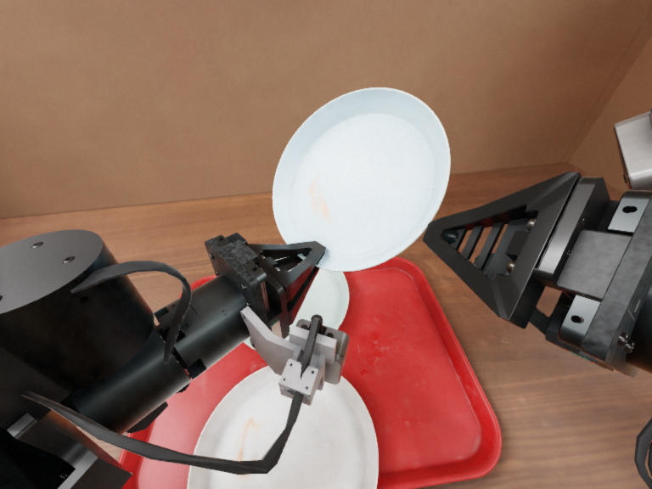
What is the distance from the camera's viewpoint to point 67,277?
0.11 meters

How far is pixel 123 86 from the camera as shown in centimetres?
49.0

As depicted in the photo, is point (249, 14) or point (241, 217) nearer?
point (249, 14)

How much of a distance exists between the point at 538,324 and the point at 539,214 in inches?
4.05

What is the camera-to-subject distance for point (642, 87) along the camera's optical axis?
567mm

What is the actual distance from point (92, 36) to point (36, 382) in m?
0.59

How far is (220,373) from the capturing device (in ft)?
1.14

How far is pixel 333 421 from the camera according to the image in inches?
11.52

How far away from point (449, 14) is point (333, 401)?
677mm

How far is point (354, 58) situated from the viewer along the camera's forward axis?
0.51 m

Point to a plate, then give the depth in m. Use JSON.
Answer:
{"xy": [385, 182], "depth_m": 0.251}

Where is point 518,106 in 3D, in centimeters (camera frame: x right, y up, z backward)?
(45.3, 32.5, -60.9)

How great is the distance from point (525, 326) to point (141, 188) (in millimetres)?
757

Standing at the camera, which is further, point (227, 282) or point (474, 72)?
point (474, 72)

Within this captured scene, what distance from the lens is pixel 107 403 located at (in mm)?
145

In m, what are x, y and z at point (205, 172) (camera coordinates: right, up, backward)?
(-0.287, 0.172, -0.619)

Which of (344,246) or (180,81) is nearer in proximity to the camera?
(344,246)

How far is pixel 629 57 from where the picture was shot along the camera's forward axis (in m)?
0.57
